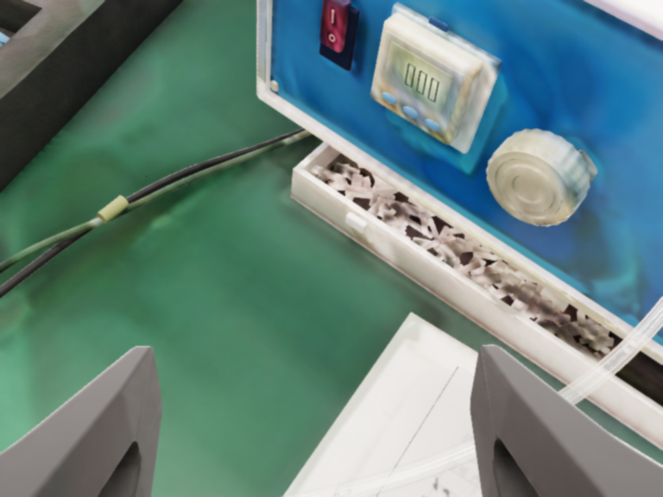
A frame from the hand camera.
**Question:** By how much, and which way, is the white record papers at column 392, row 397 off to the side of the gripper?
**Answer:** Right 2.6 centimeters

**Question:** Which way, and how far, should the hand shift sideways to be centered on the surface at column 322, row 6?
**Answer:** Right 0.3 centimeters

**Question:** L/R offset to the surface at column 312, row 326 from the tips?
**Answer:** Left 0.2 centimeters

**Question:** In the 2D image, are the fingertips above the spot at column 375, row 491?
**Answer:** Yes

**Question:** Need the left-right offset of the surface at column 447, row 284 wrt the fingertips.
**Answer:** Right 4.9 centimeters

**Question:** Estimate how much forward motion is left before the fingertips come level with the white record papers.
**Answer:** 8.9 centimeters

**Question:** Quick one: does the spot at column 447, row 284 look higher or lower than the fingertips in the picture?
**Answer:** Higher

